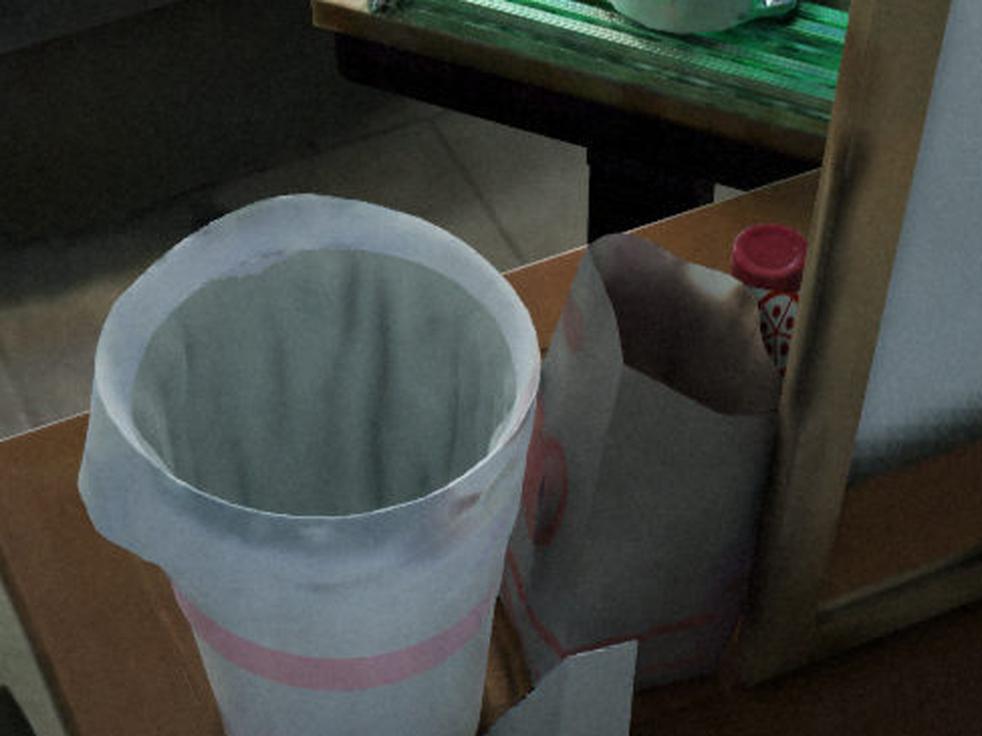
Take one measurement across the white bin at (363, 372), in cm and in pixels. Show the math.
Actual size ≈ 23.3 cm
Edges: (81, 464), (507, 537)
Size in pixels = √((507 − 81)² + (537 − 464)²) = 432 px
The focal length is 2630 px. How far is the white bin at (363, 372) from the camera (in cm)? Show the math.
Depth = focal length × actual size ÷ size in pixels = 2630 × 23.3 ÷ 432 = 141.8 cm
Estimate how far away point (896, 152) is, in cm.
129.4
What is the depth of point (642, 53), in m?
2.165
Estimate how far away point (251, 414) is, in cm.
155.0
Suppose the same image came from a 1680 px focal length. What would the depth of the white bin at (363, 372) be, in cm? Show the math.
Depth = focal length × actual size ÷ size in pixels = 1680 × 23.3 ÷ 432 = 90.6 cm
